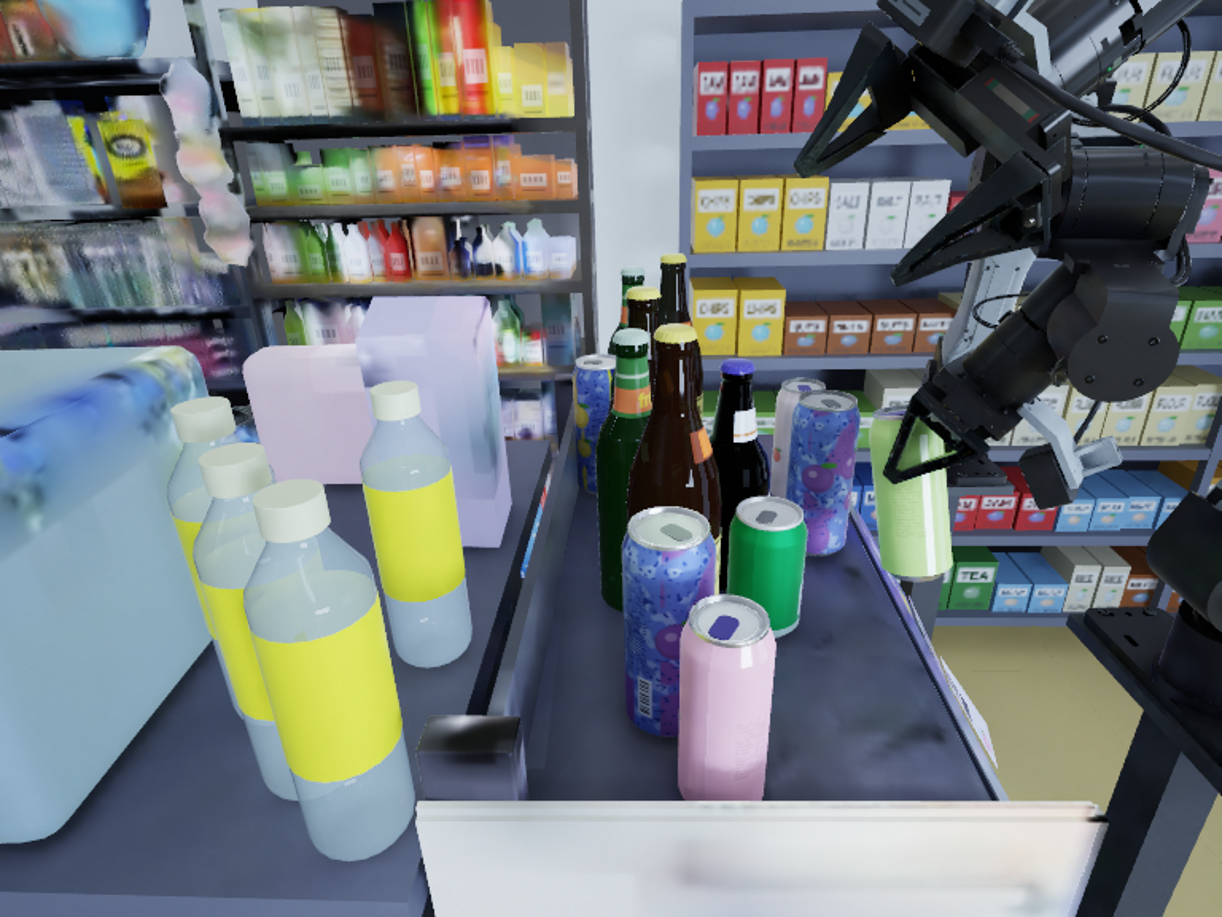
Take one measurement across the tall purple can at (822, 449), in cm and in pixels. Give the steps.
True size: about 17.3 cm
Opposite edges: (811, 555), (829, 390)
Apparent size = sqrt((829 - 811)^2 + (555 - 390)^2) = 166 px
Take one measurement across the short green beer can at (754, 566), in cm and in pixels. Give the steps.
True size: about 6.3 cm
Opposite edges: (728, 565), (803, 568)
Apparent size = sqrt((803 - 728)^2 + (568 - 565)^2) = 75 px
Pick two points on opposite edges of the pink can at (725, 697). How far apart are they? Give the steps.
True size: about 5.6 cm
Opposite edges: (679, 696), (771, 698)
Apparent size = sqrt((771 - 679)^2 + (698 - 696)^2) = 92 px
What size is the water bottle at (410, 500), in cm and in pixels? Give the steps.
True size: about 24.4 cm
Opposite edges: (393, 380), (434, 667)
Apparent size = sqrt((434 - 393)^2 + (667 - 380)^2) = 290 px
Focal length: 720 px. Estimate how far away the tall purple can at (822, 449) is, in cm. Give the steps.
Depth = focal length * true size / apparent size = 720 * 17.3 / 166 = 75.0 cm
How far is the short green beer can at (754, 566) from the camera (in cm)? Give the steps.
Depth = focal length * true size / apparent size = 720 * 6.3 / 75 = 60.5 cm
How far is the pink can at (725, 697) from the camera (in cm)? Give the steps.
Depth = focal length * true size / apparent size = 720 * 5.6 / 92 = 43.8 cm
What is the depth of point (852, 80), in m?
0.41
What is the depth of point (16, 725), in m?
0.43
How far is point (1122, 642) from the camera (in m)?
0.58
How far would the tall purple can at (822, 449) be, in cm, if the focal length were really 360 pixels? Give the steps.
Depth = focal length * true size / apparent size = 360 * 17.3 / 166 = 37.5 cm
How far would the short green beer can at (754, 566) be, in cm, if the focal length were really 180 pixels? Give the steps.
Depth = focal length * true size / apparent size = 180 * 6.3 / 75 = 15.1 cm
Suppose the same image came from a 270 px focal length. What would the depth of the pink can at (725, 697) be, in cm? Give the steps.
Depth = focal length * true size / apparent size = 270 * 5.6 / 92 = 16.4 cm
